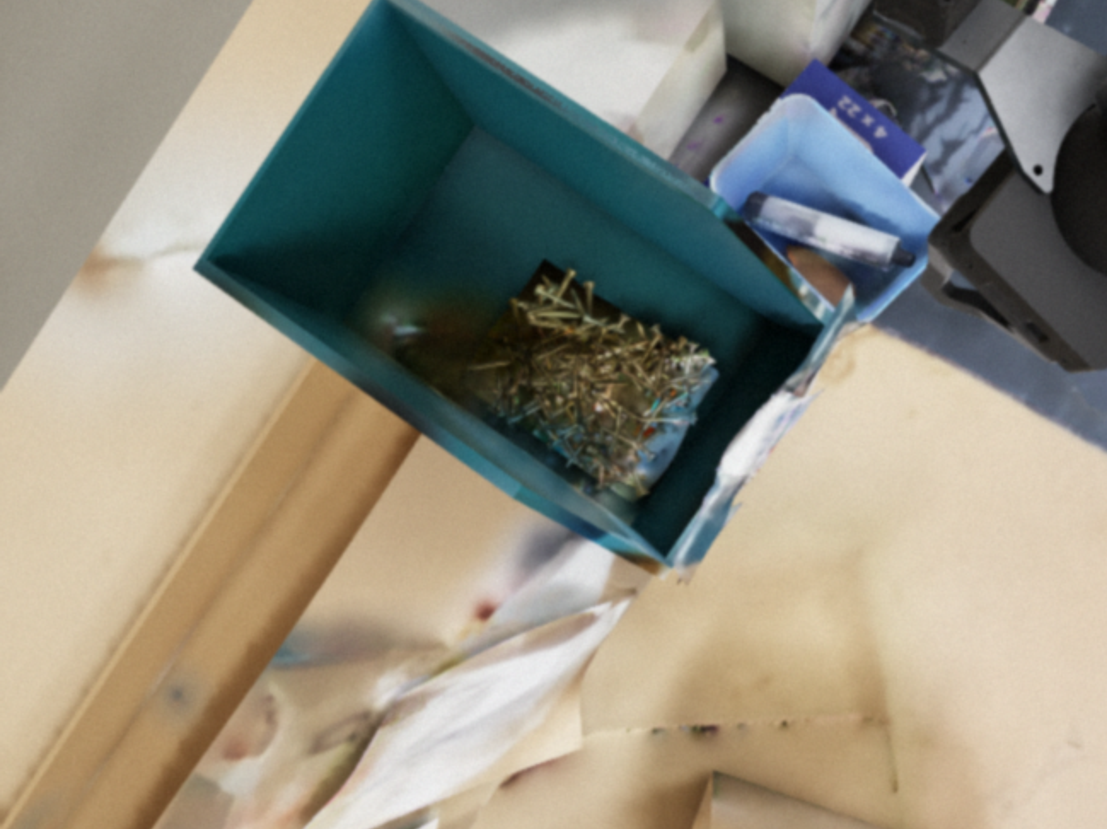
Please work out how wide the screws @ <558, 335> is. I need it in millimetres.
73 mm
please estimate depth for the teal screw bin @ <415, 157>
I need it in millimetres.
411 mm
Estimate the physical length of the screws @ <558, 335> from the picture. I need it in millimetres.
107 mm
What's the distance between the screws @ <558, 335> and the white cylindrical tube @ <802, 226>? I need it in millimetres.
144 mm
